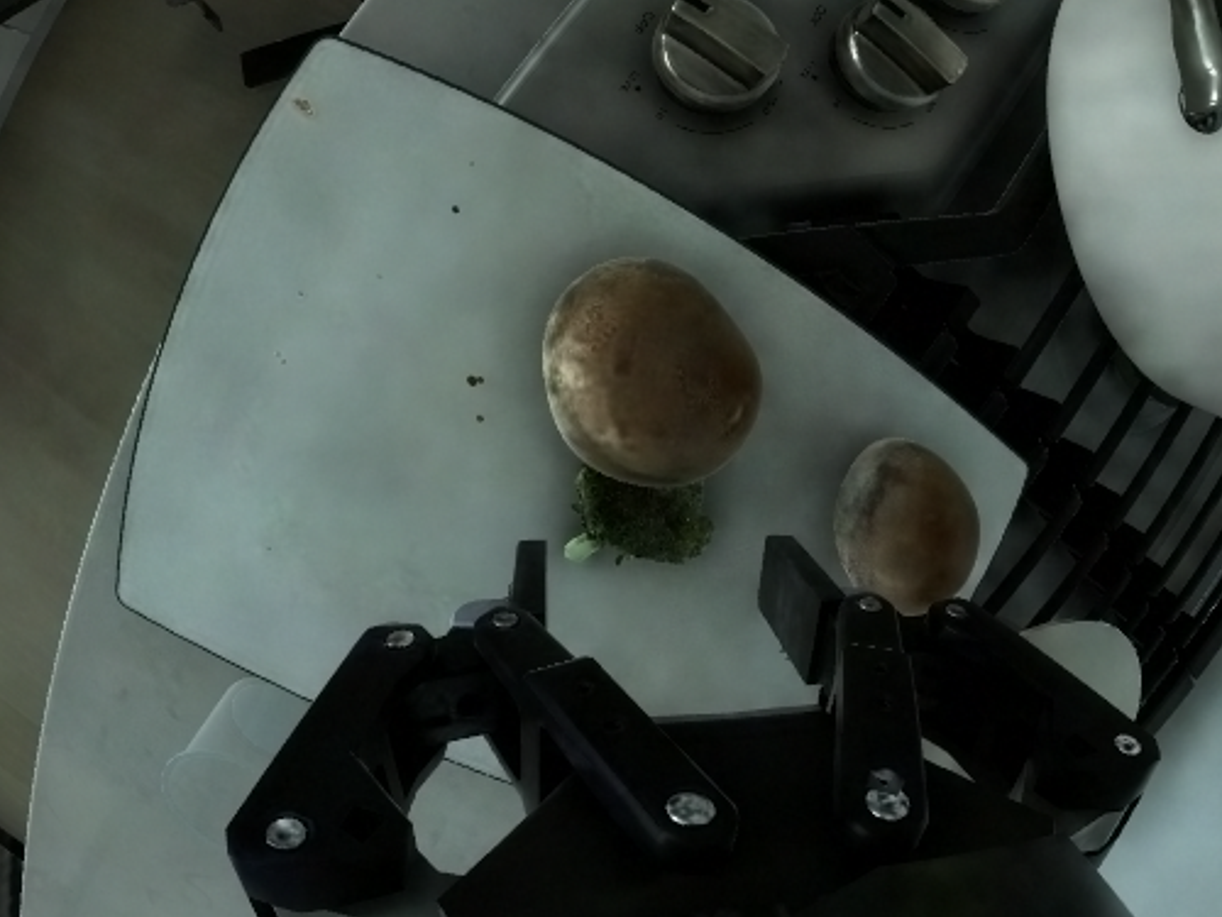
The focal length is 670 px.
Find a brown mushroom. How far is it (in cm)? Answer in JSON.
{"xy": [641, 355], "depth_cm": 14.8}
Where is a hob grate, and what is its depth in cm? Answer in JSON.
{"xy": [900, 235], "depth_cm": 18.9}
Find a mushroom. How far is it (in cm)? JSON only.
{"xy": [907, 519], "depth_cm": 17.1}
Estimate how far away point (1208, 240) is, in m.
0.107
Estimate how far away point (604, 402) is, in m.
0.152
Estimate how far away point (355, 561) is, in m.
0.217
